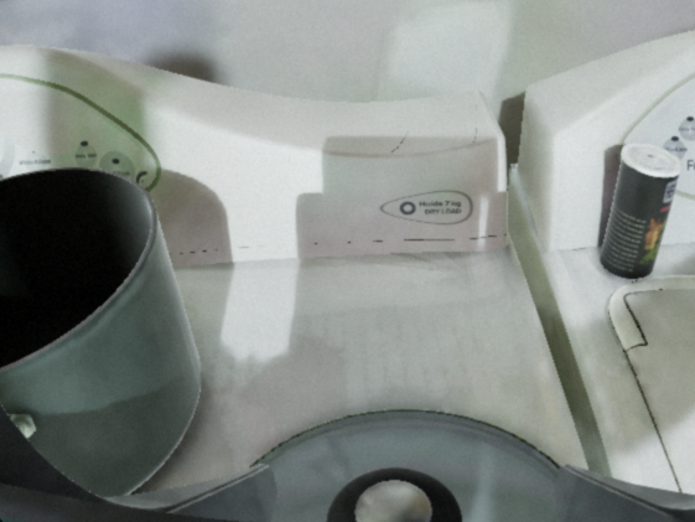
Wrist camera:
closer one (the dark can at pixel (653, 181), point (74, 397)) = point (74, 397)
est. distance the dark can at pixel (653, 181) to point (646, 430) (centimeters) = 15.6
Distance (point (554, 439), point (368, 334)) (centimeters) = 13.8
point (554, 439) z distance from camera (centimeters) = 31.5
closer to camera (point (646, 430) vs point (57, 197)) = point (646, 430)
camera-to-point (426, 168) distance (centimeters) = 44.6
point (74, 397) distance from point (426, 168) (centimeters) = 29.2
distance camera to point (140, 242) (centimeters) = 36.7
